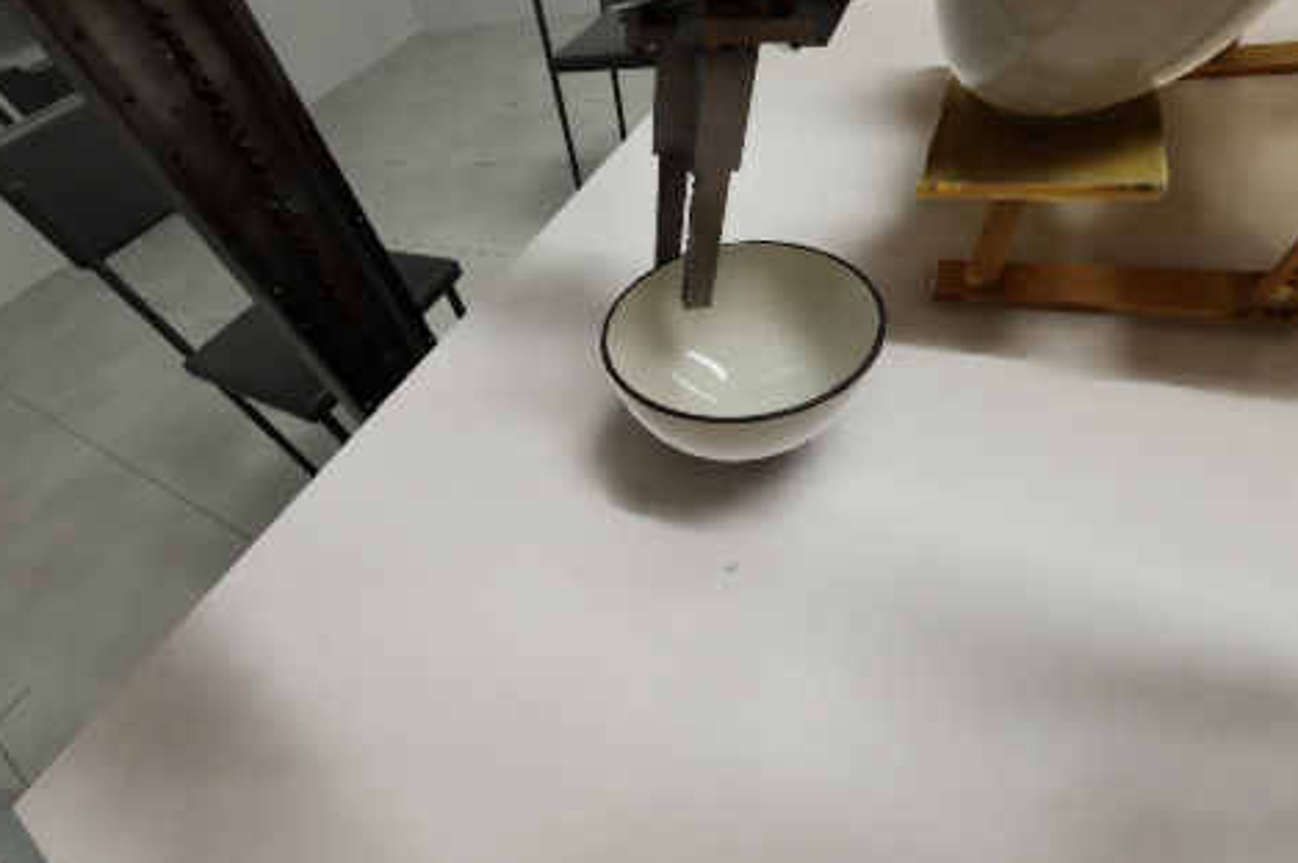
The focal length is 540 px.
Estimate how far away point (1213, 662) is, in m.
0.172
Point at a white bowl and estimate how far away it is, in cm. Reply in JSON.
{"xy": [740, 360], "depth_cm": 27.6}
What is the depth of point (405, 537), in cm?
27.5
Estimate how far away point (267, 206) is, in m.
0.517
